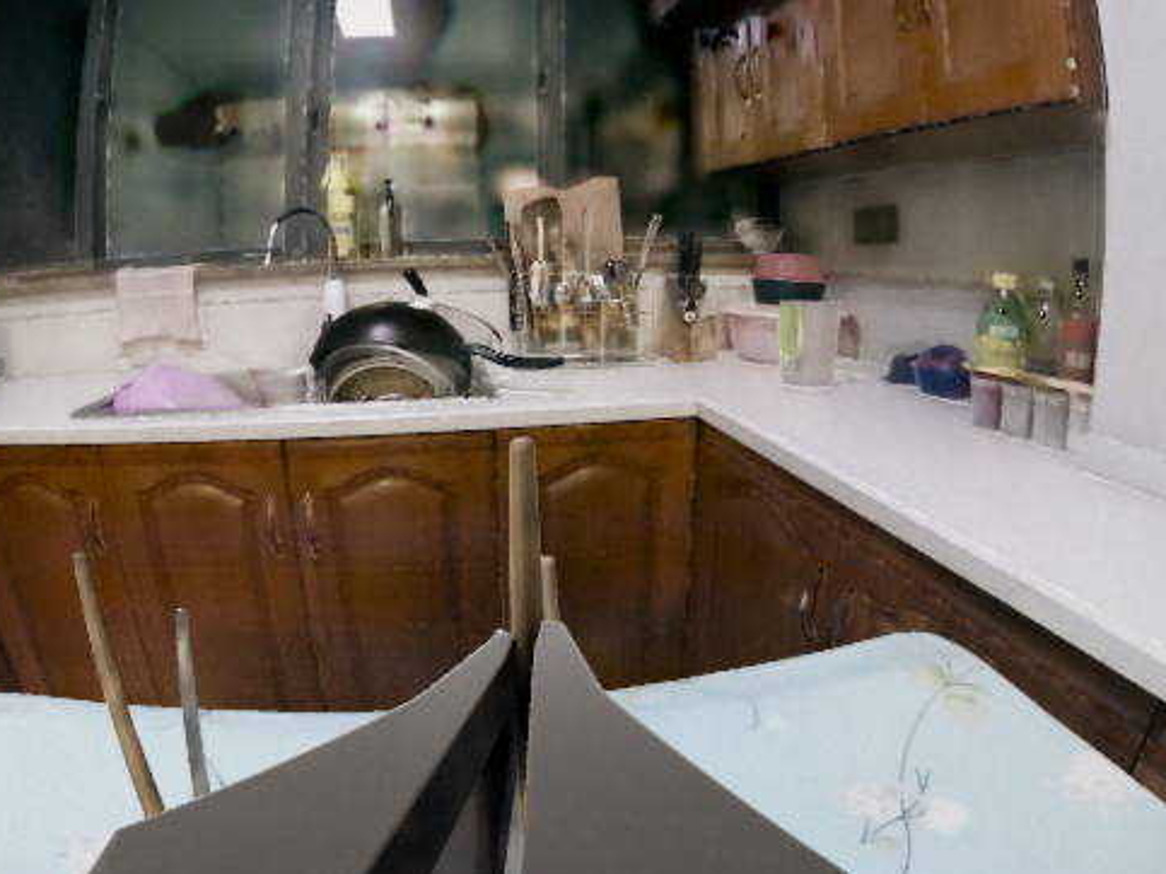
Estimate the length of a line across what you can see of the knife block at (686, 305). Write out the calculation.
True size ~ 30.3 cm
Endpoints: (686, 231), (686, 361)
Size in pixels = 361 - 231 = 130 px
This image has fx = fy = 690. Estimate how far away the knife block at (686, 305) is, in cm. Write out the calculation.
Distance from the camera = focal length * true size / size in pixels = 690 * 30.3 / 130 = 160.8 cm
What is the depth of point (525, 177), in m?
1.823
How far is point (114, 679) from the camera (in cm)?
14.5
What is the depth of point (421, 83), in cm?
171.8
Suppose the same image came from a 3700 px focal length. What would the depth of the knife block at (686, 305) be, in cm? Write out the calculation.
Distance from the camera = focal length * true size / size in pixels = 3700 * 30.3 / 130 = 862.4 cm
